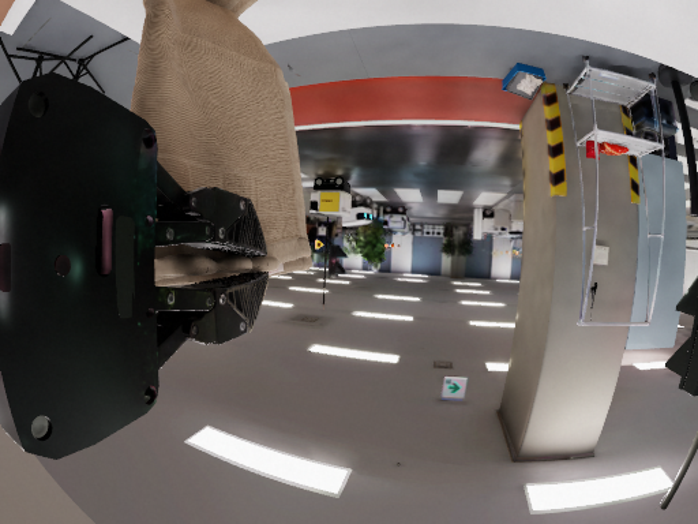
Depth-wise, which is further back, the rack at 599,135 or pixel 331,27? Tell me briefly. I think the rack at 599,135.
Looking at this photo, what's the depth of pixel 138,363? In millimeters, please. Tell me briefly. Close to 65 millimeters.
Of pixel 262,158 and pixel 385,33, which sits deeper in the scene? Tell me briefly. It's pixel 385,33.
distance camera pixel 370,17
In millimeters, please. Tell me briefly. 404 millimeters.
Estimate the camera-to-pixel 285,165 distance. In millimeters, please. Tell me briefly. Roughly 264 millimeters.
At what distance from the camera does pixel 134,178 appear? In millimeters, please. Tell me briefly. I'd estimate 65 millimeters.
